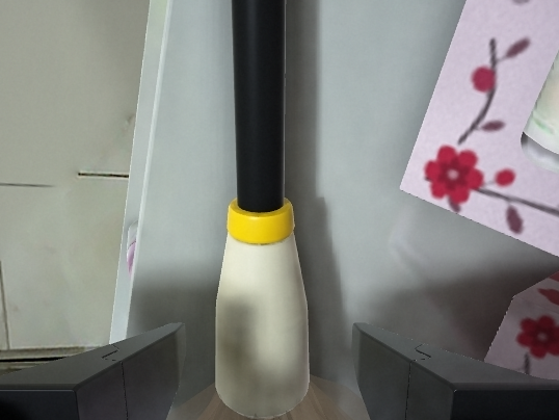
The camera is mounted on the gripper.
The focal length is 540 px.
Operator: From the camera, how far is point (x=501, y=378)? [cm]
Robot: I'd say 10.1cm.
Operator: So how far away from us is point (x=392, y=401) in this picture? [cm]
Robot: Point (x=392, y=401) sits about 12.9cm away.
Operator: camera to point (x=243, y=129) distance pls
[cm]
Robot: Around 14.5cm.
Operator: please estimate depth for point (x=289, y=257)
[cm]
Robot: Around 16.0cm.
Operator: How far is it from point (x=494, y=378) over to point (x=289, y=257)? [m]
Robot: My estimate is 0.072m.
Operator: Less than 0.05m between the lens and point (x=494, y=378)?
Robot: No.
